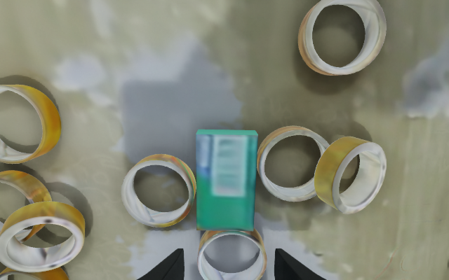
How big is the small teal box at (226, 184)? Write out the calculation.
True span ~ 5.1 cm
Edges: (226, 129), (226, 230)
Span in the image = 230 - 129 = 101 px
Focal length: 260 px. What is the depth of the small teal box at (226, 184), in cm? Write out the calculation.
Distance = focal length * true span / span in the image = 260 * 5.1 / 101 = 13.1 cm
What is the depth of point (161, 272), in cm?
8.8
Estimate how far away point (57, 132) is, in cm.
12.8
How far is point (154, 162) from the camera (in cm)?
12.3
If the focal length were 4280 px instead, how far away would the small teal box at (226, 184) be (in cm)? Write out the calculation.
Distance = focal length * true span / span in the image = 4280 * 5.1 / 101 = 216.1 cm
